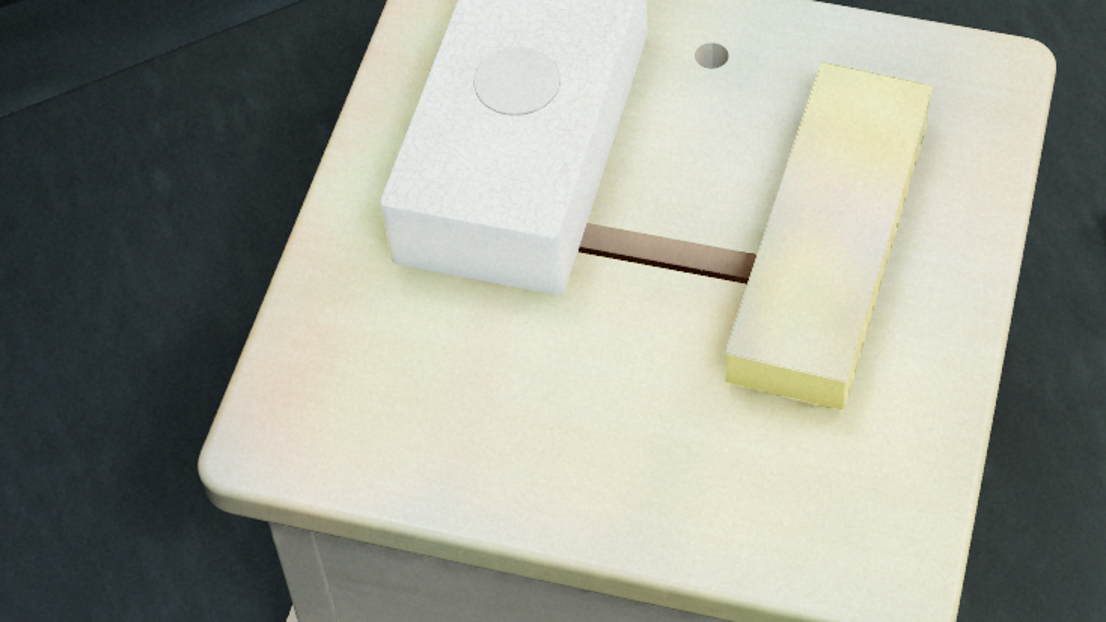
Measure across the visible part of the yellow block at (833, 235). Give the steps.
Real size ≈ 2.6 cm
Edge pixels: (770, 217), (890, 252)
Size in the image = sqrt((890 - 770)^2 + (252 - 217)^2) = 125 px
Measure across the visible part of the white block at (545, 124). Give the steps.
Real size ≈ 4.1 cm
Edge pixels: (425, 86), (611, 146)
Size in the image = sqrt((611 - 425)^2 + (146 - 86)^2) = 195 px
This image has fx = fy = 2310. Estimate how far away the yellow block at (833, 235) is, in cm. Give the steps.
Distance = focal length * real size / size in the image = 2310 * 2.6 / 125 = 48.0 cm
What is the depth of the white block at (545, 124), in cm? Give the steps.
Distance = focal length * real size / size in the image = 2310 * 4.1 / 195 = 48.6 cm
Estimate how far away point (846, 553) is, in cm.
43.8
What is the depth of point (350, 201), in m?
0.489
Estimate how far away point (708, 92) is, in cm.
50.5
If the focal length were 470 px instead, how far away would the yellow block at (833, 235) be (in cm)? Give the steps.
Distance = focal length * real size / size in the image = 470 * 2.6 / 125 = 9.8 cm
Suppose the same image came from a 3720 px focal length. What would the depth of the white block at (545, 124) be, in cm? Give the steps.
Distance = focal length * real size / size in the image = 3720 * 4.1 / 195 = 78.2 cm
